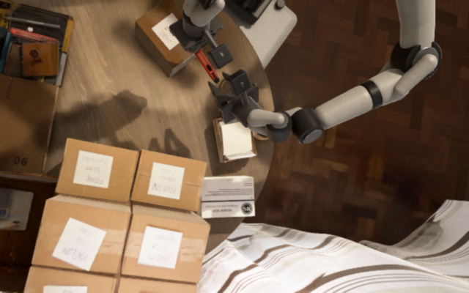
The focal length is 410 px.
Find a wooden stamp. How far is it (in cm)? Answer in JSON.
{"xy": [41, 56], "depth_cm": 104.6}
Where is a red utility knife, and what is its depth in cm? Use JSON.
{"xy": [207, 67], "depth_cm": 98.8}
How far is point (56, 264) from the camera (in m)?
0.72
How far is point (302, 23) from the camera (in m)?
2.11
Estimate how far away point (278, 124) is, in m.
0.89
